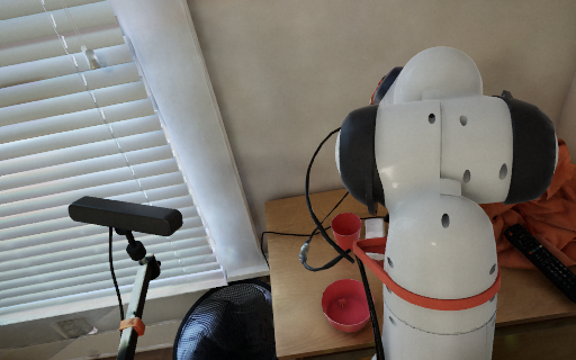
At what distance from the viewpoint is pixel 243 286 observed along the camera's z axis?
152.5 centimetres

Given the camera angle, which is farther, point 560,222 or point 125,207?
point 560,222

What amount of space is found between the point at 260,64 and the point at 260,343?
1.21 m

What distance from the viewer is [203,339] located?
1502mm

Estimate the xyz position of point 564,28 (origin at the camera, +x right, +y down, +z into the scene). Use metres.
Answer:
(0.664, -0.364, 1.068)

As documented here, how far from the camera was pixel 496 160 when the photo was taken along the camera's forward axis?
413mm

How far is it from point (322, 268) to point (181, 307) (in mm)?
1320

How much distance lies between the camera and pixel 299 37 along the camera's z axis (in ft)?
3.33

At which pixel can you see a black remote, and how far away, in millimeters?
(559, 271), 996 millimeters

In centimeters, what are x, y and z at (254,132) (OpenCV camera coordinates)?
(-8.8, -12.7, 118.1)

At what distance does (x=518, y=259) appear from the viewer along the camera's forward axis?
1.05 meters

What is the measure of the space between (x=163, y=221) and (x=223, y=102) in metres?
0.57

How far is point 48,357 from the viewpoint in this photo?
184.6 centimetres

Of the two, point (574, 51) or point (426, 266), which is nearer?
point (426, 266)

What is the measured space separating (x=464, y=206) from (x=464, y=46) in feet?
2.63

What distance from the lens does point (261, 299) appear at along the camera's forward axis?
1.53 meters

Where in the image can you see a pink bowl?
[334,314]

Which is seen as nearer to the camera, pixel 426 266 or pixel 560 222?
pixel 426 266

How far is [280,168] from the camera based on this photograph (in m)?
1.28
